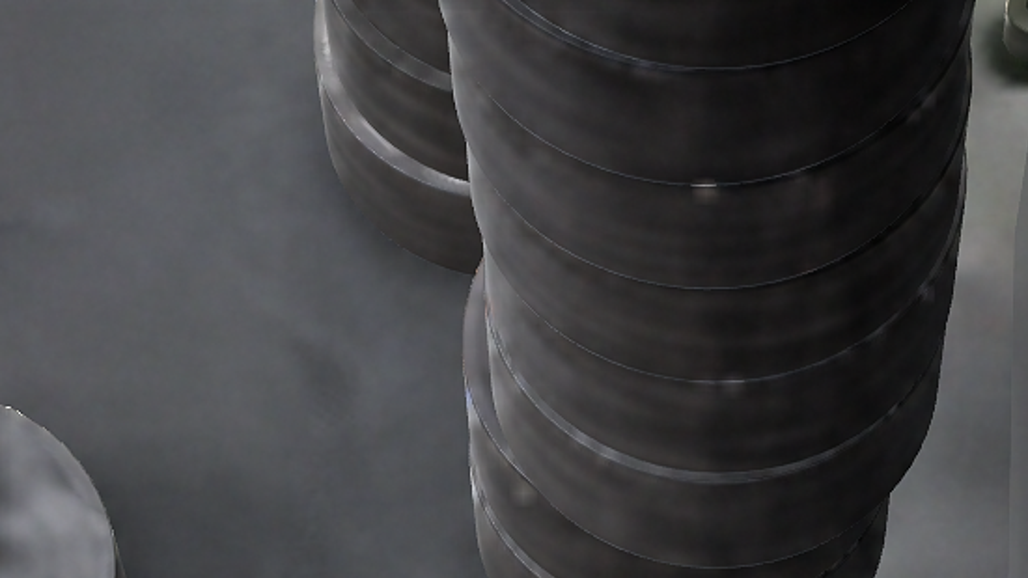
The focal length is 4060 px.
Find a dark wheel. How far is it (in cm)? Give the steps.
Pixel: (653, 144)
Opposite edges: (488, 93), (917, 93)
Size in the image = 917 - 488 = 429 px
Actual size ≈ 7.5 cm
Depth = focal length · actual size / size in the image = 4060 · 7.5 / 429 = 71.0 cm
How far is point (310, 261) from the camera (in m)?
0.99
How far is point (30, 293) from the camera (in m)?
0.99
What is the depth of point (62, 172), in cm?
100.3
